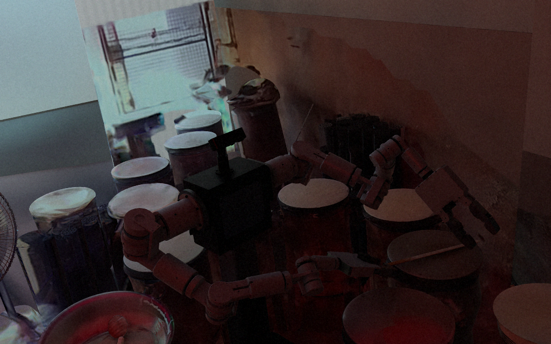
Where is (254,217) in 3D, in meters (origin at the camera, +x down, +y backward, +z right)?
(0.184, -2.088, -0.085)

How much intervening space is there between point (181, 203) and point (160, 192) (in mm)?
1128

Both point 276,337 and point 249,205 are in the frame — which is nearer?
point 249,205

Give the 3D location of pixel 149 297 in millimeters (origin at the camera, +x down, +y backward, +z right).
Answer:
(555, -2313, -558)

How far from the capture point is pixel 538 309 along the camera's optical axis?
1.814 meters

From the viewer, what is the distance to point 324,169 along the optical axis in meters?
2.229

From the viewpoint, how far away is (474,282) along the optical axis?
6.803ft

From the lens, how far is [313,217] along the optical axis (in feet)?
8.794

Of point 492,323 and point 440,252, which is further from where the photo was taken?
point 492,323

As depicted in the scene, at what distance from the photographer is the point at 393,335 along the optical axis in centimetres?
177.8

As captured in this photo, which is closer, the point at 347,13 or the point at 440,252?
the point at 440,252

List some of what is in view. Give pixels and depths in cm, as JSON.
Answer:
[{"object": "pale disc", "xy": [336, 190], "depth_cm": 285.1}, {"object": "long wooden stick", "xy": [436, 251], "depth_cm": 218.8}]

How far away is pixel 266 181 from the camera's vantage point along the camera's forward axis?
2.099 metres

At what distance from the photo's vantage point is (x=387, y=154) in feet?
6.233

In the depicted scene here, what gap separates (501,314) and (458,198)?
0.428m

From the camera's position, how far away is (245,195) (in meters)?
2.030

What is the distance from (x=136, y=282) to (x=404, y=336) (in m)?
1.222

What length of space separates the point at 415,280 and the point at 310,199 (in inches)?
33.20
